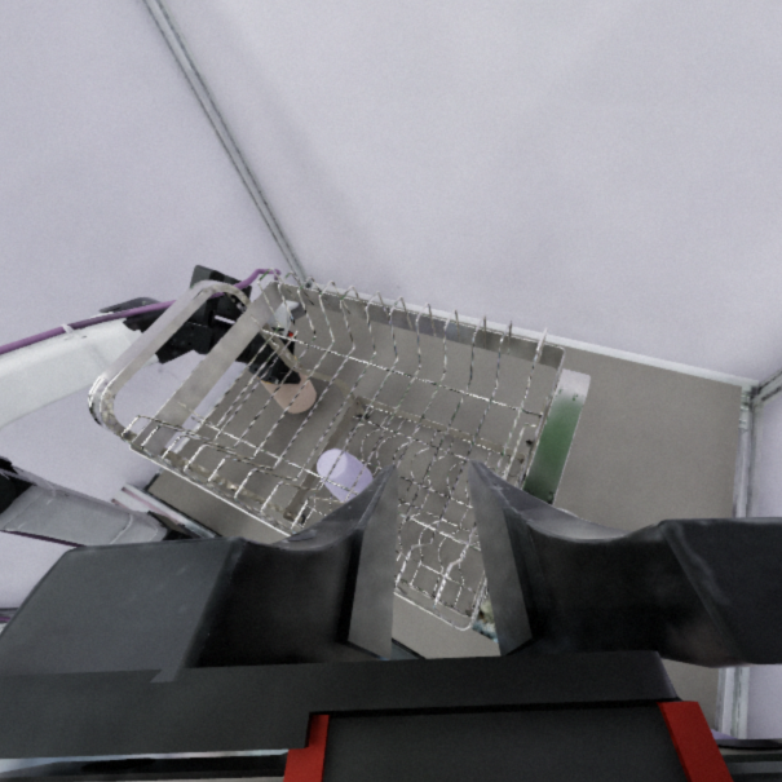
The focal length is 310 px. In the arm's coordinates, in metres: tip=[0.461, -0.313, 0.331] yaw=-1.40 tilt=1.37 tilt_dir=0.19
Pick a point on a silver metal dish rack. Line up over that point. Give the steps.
Silver metal dish rack: at (547, 475)
Where the gripper would land: (460, 559)
Error right in the image ≈ 0.064 m
Error up in the image ≈ 0.009 m
Image right, in the arm's axes = (cos(yaw), sin(yaw)) = (cos(-1.40), sin(-1.40)) = (0.170, -0.985)
Image up, in the arm's axes = (-sin(yaw), cos(yaw)) = (0.985, 0.170)
Move = error right × image right + error up × image up = 0.064 × (0.170, -0.985) + 0.009 × (0.985, 0.170) = (0.020, -0.062) m
Goal = tip + move = (0.461, -0.313) + (0.020, -0.062) = (0.481, -0.375) m
Length of the move = √(0.020² + (-0.062)²) = 0.065 m
Already lined up (within 0.02 m)? 0.065 ≥ 0.02, so no
